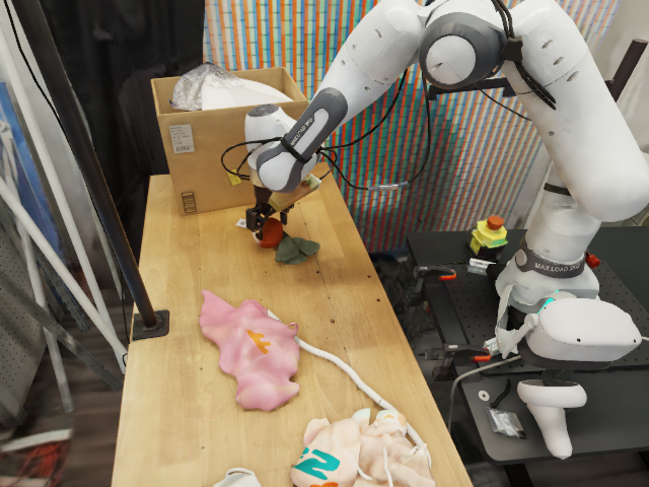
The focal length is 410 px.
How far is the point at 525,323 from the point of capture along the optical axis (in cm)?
72.1

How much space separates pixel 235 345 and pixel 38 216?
1.361 metres

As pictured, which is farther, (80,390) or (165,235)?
(80,390)

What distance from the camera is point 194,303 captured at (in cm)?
97.6

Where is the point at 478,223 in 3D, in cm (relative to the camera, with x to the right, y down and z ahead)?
(40.3, -5.2, 108.4)

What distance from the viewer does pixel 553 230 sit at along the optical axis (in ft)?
2.532

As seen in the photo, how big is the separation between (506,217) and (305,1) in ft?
4.866

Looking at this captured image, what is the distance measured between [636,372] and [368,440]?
0.602 metres

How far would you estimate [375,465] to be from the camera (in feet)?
2.208

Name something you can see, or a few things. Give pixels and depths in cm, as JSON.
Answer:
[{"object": "small plastic bag", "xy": [498, 417], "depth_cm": 76.9}, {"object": "headset", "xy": [608, 336], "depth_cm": 64.9}, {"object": "pink cloth", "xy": [241, 333], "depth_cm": 85.4}, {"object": "controller", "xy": [557, 433], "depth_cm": 68.5}, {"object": "vegetable plushie", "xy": [274, 230], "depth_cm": 108.7}, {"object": "emergency stop button", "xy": [491, 229], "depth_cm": 106.0}]

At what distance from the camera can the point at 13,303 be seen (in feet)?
4.922

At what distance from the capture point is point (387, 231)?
209.3cm

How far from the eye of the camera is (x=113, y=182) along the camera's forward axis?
4.911 feet

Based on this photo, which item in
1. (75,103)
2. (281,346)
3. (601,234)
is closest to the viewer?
(75,103)

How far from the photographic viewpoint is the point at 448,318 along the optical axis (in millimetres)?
943

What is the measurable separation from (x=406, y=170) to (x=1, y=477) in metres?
1.950

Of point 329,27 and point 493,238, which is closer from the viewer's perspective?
point 493,238

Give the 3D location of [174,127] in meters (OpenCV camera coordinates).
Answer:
(-0.372, -0.289, 1.028)
